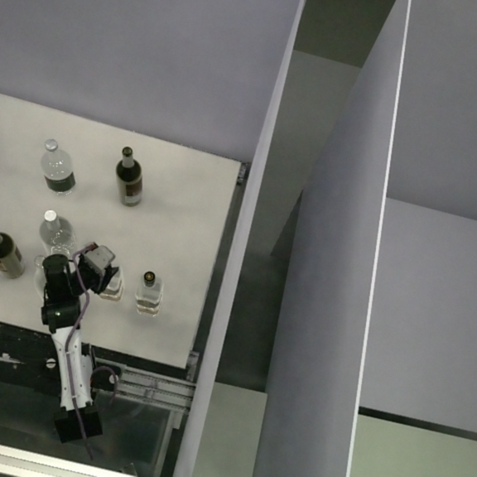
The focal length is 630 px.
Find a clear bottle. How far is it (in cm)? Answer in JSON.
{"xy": [55, 166], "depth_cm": 178.8}
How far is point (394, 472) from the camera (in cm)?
178.9
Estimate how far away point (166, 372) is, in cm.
179.8
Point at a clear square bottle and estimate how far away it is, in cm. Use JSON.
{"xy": [146, 301], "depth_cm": 168.3}
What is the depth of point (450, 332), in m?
1.981
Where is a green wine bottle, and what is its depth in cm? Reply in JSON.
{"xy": [127, 168], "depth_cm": 176.2}
